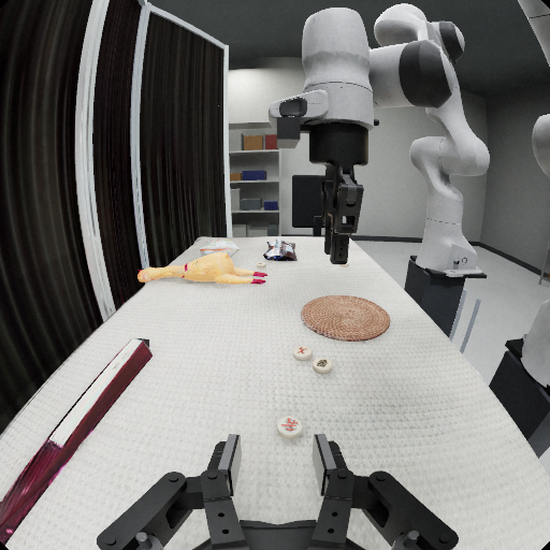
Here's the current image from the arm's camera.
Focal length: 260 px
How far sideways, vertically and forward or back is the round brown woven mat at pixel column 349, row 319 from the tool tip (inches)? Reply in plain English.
To get to the round brown woven mat: 4.9 inches to the right, 1.2 inches up and 11.3 inches forward.
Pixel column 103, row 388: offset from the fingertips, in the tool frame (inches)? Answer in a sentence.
The hand-frame displacement from the fingertips to pixel column 103, row 388 is 7.8 inches to the left, 0.9 inches down and 4.0 inches forward.
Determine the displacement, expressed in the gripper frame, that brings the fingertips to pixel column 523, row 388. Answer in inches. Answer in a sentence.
In the gripper's own frame, the offset from the fingertips to pixel column 523, row 388 is 14.7 inches to the right, 2.5 inches down and 4.1 inches forward.
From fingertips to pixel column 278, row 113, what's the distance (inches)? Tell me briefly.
approx 12.3 inches
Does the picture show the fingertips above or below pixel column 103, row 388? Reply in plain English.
In the picture, the fingertips are below pixel column 103, row 388.
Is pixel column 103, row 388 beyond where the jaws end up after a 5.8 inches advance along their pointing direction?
no
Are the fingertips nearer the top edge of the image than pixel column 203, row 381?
No.
